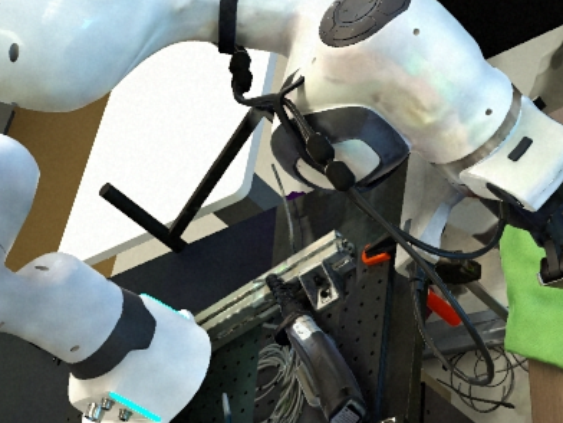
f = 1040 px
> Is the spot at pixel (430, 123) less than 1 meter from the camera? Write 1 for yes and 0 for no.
1
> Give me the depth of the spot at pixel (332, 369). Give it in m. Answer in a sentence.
It's about 1.15 meters away.
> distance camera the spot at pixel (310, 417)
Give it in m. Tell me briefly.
Depth: 1.20 meters.
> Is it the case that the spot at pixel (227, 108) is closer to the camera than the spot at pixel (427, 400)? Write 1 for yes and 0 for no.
0
